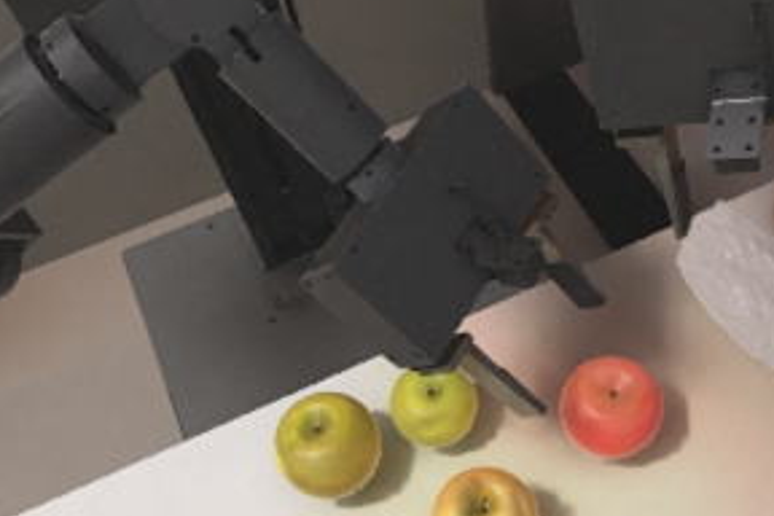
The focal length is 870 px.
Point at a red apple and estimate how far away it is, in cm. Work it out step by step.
Location: (624, 407)
Edge pixels: (559, 407), (663, 407)
Apparent size = 663 − 559 = 104 px
True size ≈ 7.5 cm
Distance = focal length × true size ÷ apparent size = 870 × 7.5 ÷ 104 = 62.7 cm
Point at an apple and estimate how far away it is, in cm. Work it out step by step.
Location: (339, 425)
Edge pixels: (274, 446), (381, 446)
Apparent size = 381 − 274 = 107 px
True size ≈ 7.6 cm
Distance = focal length × true size ÷ apparent size = 870 × 7.6 ÷ 107 = 61.8 cm
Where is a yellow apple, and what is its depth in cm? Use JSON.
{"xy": [498, 511], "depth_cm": 58.6}
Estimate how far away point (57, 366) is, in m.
1.67
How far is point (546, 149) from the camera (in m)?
1.86
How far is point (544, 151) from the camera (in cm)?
186.1
